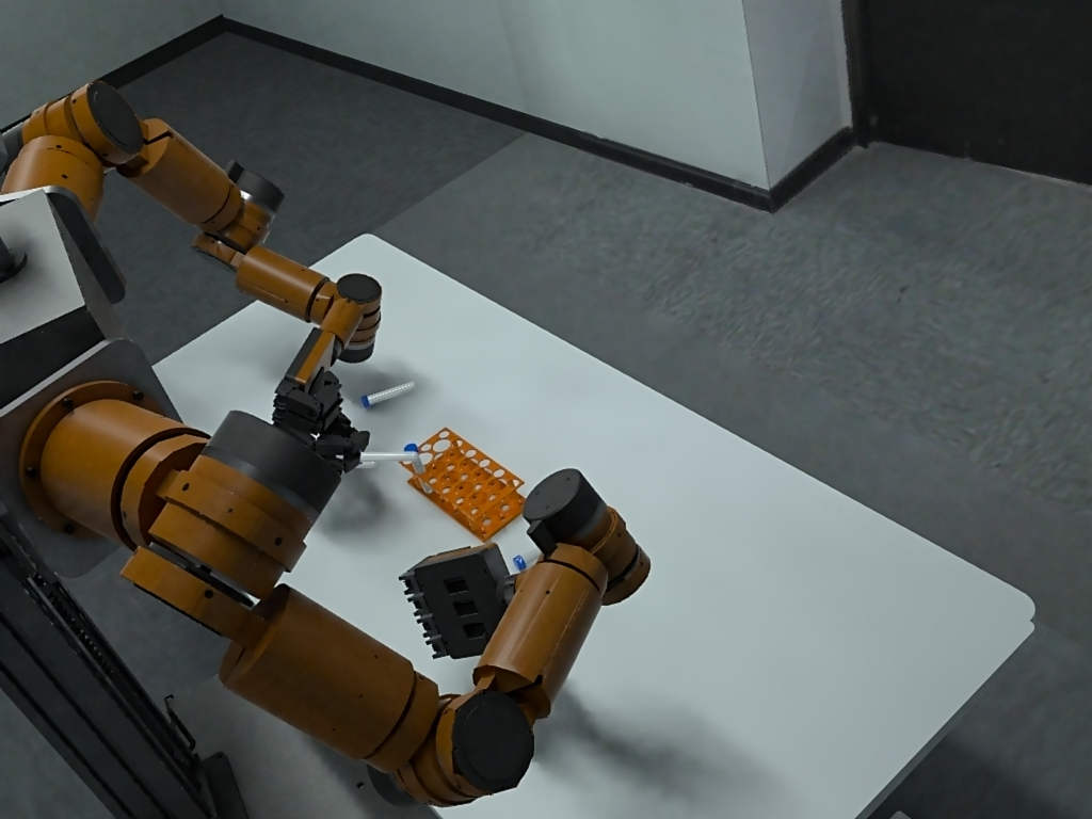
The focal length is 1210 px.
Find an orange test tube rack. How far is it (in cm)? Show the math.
Position in the image: (508, 496)
Opposite edges: (442, 510), (486, 454)
Apparent span = √((486 − 442)² + (510 − 454)²) = 71 px
Actual span ≈ 11.2 cm
Depth = focal length × actual span / apparent span = 1210 × 11.2 / 71 = 190.9 cm
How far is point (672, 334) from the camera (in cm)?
329.9
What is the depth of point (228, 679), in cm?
109.0
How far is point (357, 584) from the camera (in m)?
1.827
